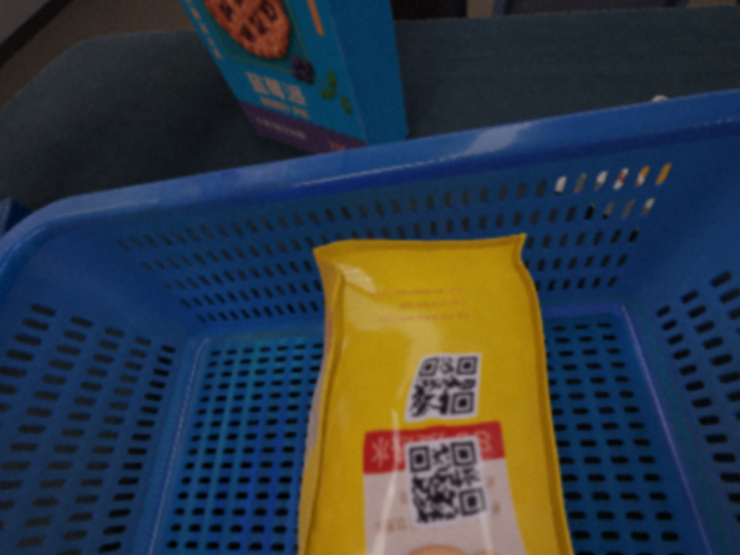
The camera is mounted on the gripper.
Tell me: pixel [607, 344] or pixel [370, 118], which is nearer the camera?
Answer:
pixel [607, 344]
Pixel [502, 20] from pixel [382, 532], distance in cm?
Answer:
42.6 centimetres
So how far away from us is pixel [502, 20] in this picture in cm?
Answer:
34.7 centimetres
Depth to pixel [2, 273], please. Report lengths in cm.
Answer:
16.9 centimetres
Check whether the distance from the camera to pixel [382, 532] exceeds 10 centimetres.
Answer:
no
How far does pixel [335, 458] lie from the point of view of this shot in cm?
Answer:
8.8 centimetres
